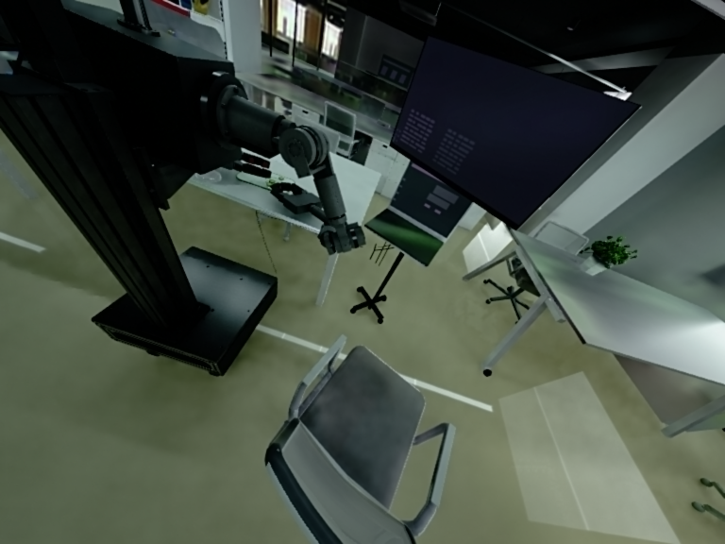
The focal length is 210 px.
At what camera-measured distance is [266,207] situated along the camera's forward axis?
1.080 meters

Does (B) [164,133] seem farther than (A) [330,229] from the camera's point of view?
No

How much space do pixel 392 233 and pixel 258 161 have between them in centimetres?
92.0

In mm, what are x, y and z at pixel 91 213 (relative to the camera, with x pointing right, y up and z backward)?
(-617, 132, -477)

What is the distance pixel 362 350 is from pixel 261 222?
171.7cm

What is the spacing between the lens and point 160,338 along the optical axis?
2.823ft

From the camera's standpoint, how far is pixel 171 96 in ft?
1.522

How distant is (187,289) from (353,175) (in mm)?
1386

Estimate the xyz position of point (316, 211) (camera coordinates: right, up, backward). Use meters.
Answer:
(-0.222, 0.295, -1.017)

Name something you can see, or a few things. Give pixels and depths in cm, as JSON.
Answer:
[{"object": "chair", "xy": [328, 442], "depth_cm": 76.3}]

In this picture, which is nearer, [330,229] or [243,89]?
[243,89]

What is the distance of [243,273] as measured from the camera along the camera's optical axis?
1187 mm

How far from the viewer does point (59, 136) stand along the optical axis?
1.277 feet

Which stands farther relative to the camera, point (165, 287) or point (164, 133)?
point (165, 287)

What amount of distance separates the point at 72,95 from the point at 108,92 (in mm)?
52

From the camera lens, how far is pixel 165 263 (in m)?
0.691

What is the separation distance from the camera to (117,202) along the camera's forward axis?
1.729 ft

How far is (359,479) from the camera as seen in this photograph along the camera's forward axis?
0.723 metres
